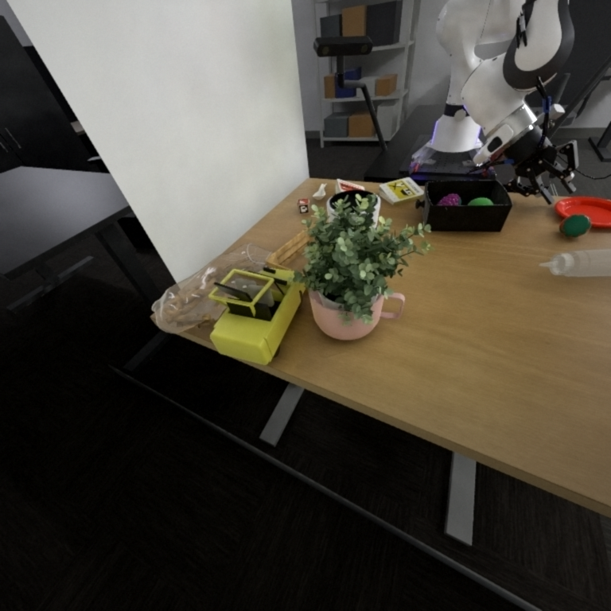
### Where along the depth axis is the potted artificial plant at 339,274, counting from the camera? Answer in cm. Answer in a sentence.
Measured from the camera, the potted artificial plant at 339,274 is 36.4 cm away.

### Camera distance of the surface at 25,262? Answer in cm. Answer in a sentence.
Along the camera's viewing axis, the surface at 25,262 is 87.6 cm out.

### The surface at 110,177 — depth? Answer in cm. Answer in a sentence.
The distance between the camera and the surface at 110,177 comes out to 141.9 cm.

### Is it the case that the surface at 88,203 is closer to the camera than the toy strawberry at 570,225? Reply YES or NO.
NO.

